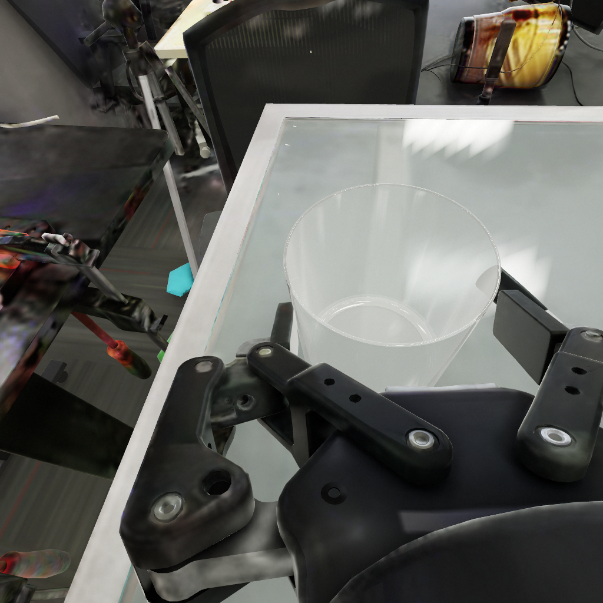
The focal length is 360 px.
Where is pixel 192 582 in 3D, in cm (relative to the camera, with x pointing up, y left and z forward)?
(-5.3, 2.1, 6.9)

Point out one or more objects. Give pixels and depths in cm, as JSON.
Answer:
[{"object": "clear cup", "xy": [366, 267], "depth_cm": 20.6}]

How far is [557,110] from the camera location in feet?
1.094

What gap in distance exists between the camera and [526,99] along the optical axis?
1.248m

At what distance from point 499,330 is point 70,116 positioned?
198.4 centimetres

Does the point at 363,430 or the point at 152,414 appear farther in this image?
the point at 152,414

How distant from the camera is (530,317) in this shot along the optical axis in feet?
0.424

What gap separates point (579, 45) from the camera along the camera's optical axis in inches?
56.16

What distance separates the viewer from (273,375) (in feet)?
0.339

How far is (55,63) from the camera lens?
149.3 centimetres

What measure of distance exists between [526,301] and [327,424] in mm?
93

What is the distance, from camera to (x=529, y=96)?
1.258 m

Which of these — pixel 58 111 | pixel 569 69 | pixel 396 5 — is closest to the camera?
pixel 396 5

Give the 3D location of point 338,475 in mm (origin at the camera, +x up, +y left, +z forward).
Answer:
(-36, -8, 75)

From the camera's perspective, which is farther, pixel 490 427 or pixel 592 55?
pixel 592 55

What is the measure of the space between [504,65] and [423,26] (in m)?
0.661

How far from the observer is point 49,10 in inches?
53.00

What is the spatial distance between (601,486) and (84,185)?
0.412m
